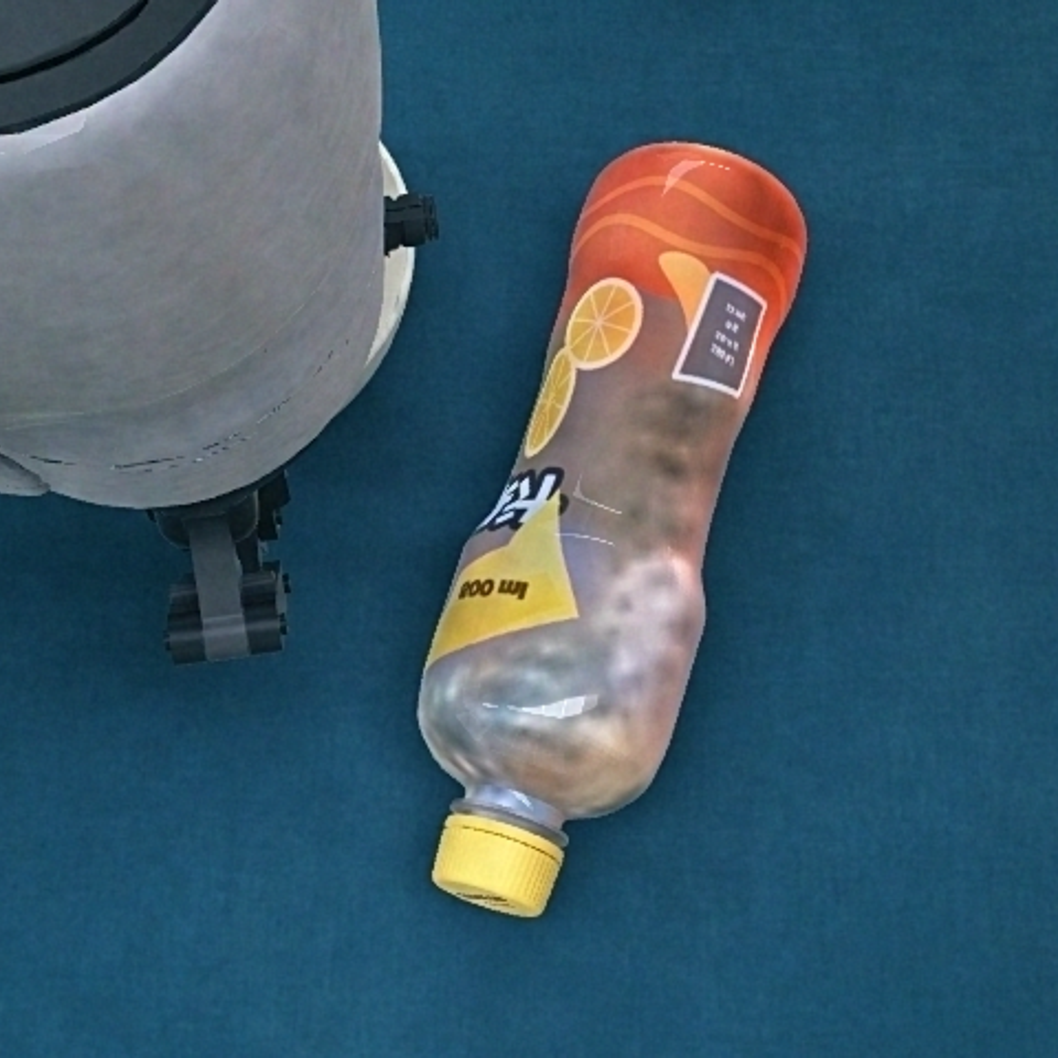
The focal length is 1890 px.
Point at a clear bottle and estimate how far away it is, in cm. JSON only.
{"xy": [547, 624], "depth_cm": 47.4}
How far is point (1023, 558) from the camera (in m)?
0.548
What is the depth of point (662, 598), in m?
0.483
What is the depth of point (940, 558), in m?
0.549
